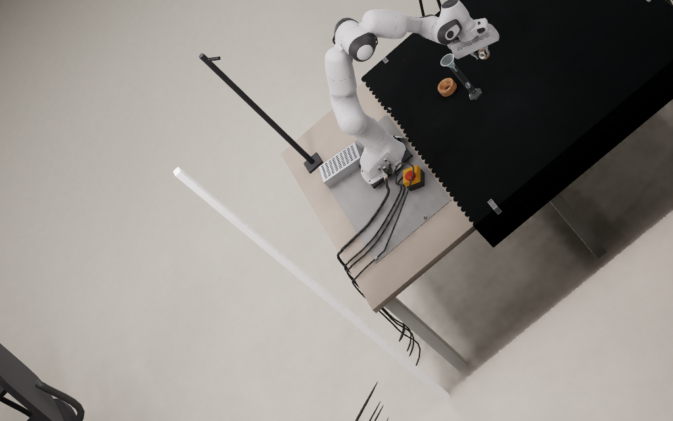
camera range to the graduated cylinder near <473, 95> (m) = 4.6
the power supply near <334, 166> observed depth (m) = 4.8
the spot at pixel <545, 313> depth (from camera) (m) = 4.7
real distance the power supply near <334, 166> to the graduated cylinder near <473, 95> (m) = 0.7
